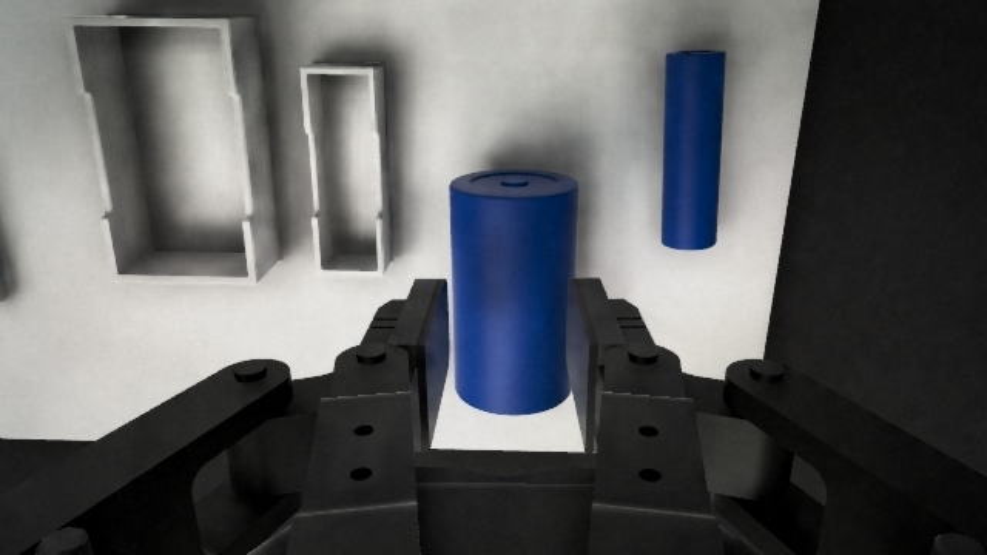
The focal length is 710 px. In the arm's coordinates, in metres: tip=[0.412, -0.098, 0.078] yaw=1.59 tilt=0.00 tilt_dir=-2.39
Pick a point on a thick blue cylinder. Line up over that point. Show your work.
Thick blue cylinder: pixel (520, 242)
Going straight down, the gripper lands at: (507, 300)
Gap right in the picture ~ 0.002 m
Gap up in the picture ~ 0.014 m
Picture right, in the arm's axes = (cos(yaw), sin(yaw)) = (cos(1.59), sin(1.59)) = (-0.019, 1.000)
Picture up, in the arm's axes = (-sin(yaw), cos(yaw)) = (-1.000, -0.019)
Move = gap right * picture right + gap up * picture up = 0.002 * (-0.019, 1.000) + 0.014 * (-1.000, -0.019) = (-0.014, 0.002) m
New position = tip + move = (0.412, -0.098) + (-0.014, 0.002) = (0.398, -0.096) m
Distance to move = sqrt((-0.014)**2 + 0.002**2) = 0.014 m
Lined up before moving (within 0.02 m)? 0.014 < 0.02, so yes
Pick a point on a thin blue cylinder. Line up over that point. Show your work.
Thin blue cylinder: pixel (687, 167)
Going straight down, the gripper lands at: (507, 300)
Gap right in the picture ~ 0.045 m
Gap up in the picture ~ 0.028 m
Picture right, in the arm's axes = (cos(yaw), sin(yaw)) = (cos(1.59), sin(1.59)) = (-0.019, 1.000)
Picture up, in the arm's axes = (-sin(yaw), cos(yaw)) = (-1.000, -0.019)
Move = gap right * picture right + gap up * picture up = 0.045 * (-0.019, 1.000) + 0.028 * (-1.000, -0.019) = (-0.029, 0.044) m
New position = tip + move = (0.412, -0.098) + (-0.029, 0.044) = (0.383, -0.054) m
Distance to move = sqrt((-0.029)**2 + 0.044**2) = 0.053 m
Lined up before moving (within 0.02 m)? 0.053 >= 0.02, so no
